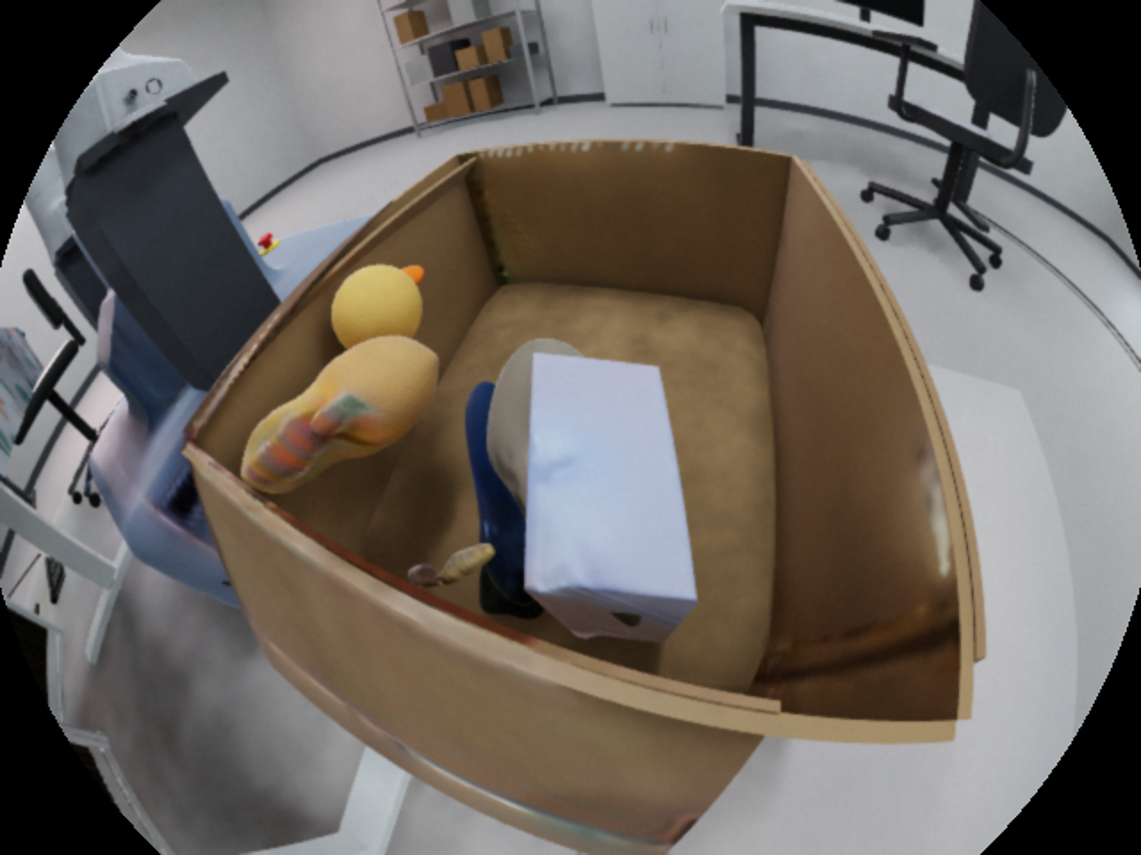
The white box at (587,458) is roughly 6.2 centimeters across.
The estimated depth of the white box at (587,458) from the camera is 17.0 centimeters.
